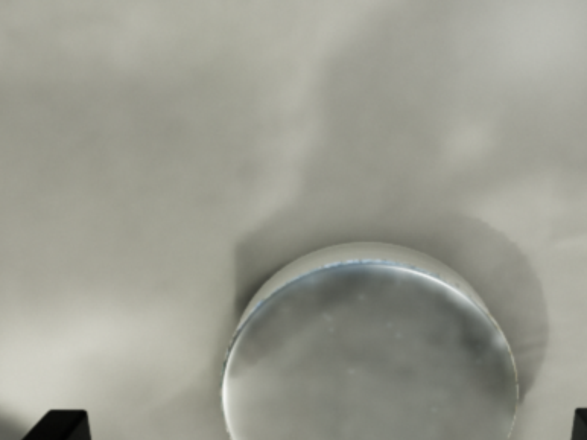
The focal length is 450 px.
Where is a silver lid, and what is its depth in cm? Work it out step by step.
Location: (355, 375)
Endpoints: (220, 379), (517, 379)
Apparent span = 517 - 220 = 297 px
Real span ≈ 6.2 cm
Depth = focal length * real span / apparent span = 450 * 6.2 / 297 = 9.4 cm
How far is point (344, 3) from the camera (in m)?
0.089
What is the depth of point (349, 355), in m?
0.092
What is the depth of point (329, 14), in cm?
9.0
